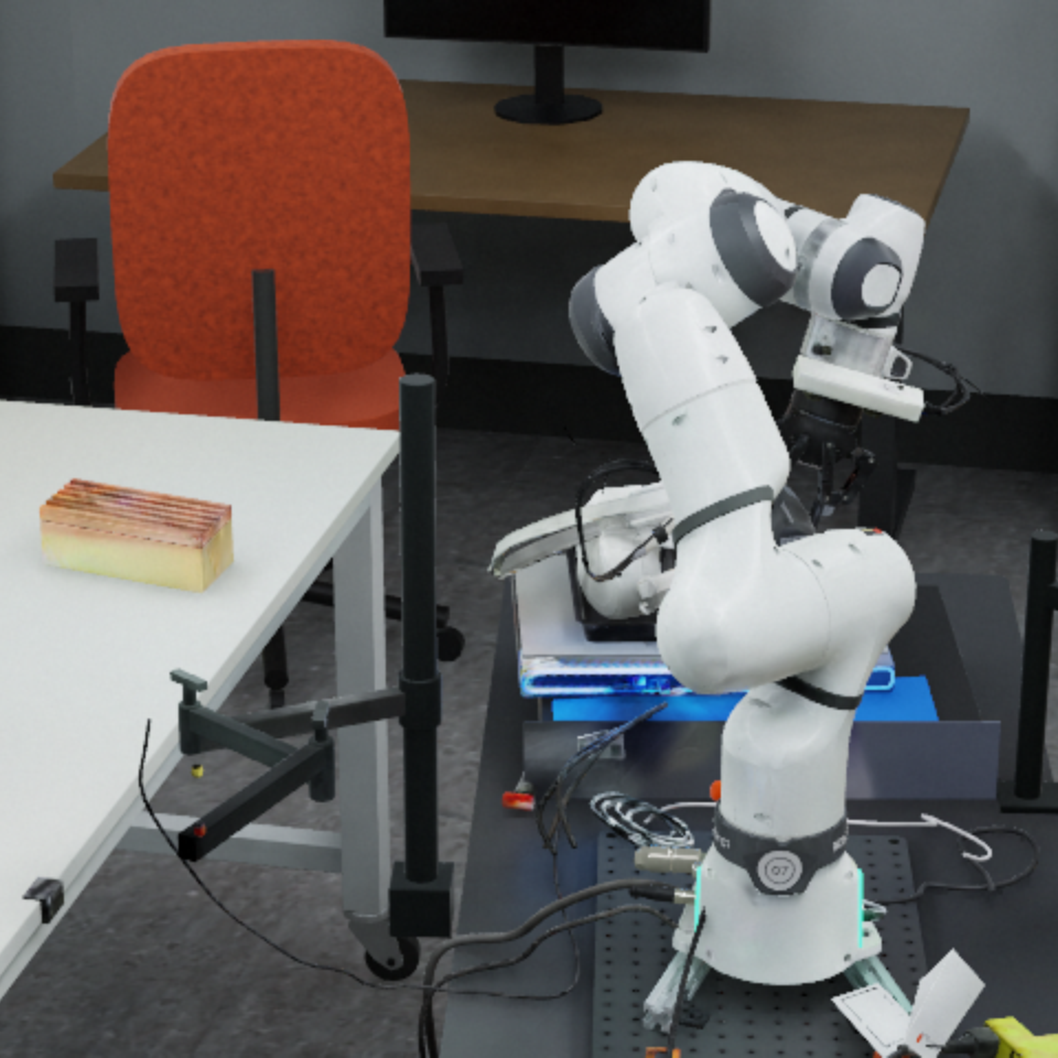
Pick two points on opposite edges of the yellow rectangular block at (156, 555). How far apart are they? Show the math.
Real span ≈ 22.8 cm
Edge pixels: (42, 557), (233, 555)
Span in pixels = √((233 - 42)² + (557 - 555)²) = 191 px
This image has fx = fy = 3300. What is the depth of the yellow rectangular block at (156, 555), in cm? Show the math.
Distance from the camera = focal length · real span / span in pixels = 3300 · 22.8 / 191 = 393.9 cm
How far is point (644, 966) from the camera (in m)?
3.037
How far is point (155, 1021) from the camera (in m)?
4.468
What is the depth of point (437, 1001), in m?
4.508
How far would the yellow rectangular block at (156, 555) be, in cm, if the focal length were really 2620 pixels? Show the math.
Distance from the camera = focal length · real span / span in pixels = 2620 · 22.8 / 191 = 312.8 cm
